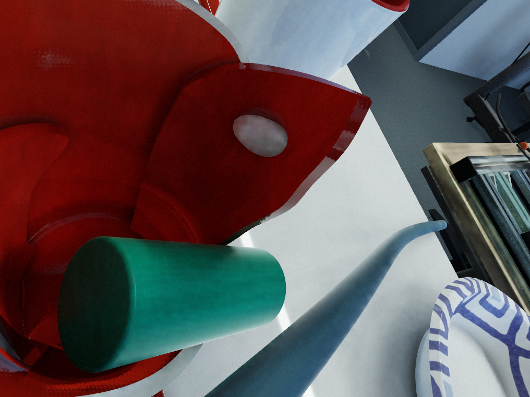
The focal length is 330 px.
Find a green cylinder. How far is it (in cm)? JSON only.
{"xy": [152, 285], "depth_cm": 6.9}
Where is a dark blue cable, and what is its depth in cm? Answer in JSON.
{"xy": [249, 384], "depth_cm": 3.8}
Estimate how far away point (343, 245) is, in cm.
22.5
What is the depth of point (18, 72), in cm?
7.2
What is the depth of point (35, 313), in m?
0.105
